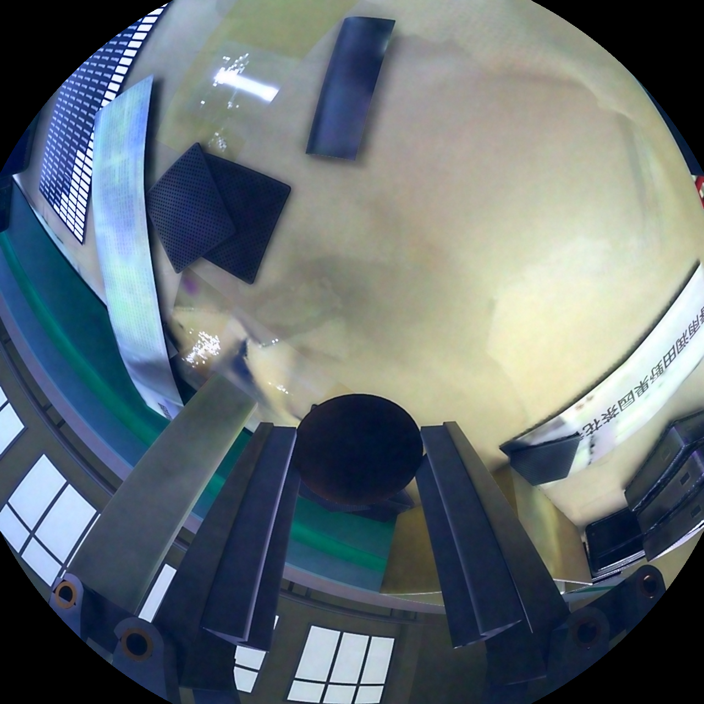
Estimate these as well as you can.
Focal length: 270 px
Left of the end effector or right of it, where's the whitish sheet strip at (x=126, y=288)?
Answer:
Left.
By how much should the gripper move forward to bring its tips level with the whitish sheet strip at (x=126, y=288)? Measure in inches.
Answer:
3.3 inches.
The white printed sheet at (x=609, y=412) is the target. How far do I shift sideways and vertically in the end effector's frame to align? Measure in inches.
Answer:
Right by 6.6 inches, then down by 0.8 inches.
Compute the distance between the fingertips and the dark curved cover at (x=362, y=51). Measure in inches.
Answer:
5.8 inches.
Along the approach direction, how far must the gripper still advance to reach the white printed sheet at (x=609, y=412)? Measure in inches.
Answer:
1.2 inches.
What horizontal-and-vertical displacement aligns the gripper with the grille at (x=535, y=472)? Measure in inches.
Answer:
Right by 5.3 inches, then down by 3.1 inches.
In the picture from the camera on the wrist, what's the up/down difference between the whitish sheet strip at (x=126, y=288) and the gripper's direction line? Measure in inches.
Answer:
Up by 2.0 inches.
